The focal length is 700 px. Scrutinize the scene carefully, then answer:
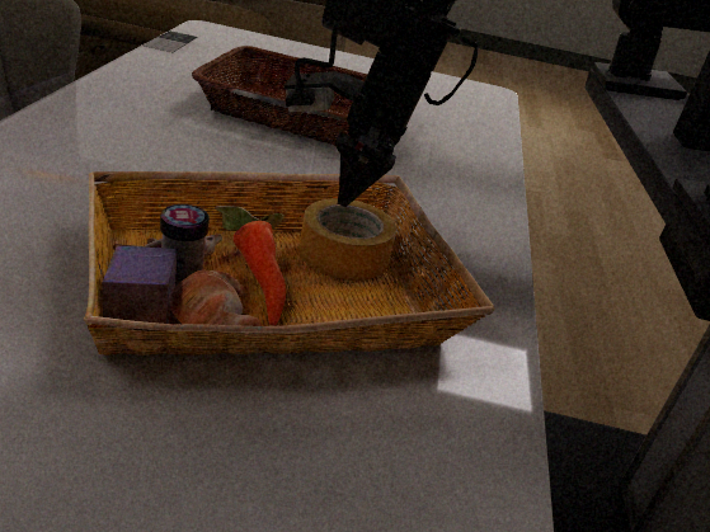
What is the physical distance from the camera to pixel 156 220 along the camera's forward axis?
82.8 centimetres

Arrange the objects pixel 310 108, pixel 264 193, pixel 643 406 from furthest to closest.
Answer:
pixel 643 406 > pixel 264 193 > pixel 310 108

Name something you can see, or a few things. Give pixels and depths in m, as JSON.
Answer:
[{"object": "yellow tape", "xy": [328, 226], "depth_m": 0.866}, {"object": "orange carrot", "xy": [245, 238], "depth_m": 0.783}]

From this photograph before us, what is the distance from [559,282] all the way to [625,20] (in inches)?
58.32

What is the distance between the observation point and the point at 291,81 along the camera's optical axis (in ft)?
2.271

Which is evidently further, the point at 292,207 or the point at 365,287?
the point at 292,207

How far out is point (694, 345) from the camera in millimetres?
2241

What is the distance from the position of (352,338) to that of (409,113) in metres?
0.228

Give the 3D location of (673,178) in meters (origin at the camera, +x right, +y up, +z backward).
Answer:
(0.350, 0.096, -0.774)

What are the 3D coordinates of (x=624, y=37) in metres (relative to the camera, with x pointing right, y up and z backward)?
(0.409, 0.348, -1.072)

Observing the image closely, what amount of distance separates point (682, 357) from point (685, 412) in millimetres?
1159

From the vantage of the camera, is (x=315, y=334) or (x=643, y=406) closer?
(x=315, y=334)

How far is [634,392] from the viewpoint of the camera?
6.492ft

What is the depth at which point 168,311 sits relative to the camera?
672 millimetres

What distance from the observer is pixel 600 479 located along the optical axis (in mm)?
1304

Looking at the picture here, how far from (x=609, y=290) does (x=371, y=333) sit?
6.477ft

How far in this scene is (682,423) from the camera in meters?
1.122

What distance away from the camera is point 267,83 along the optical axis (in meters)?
1.329
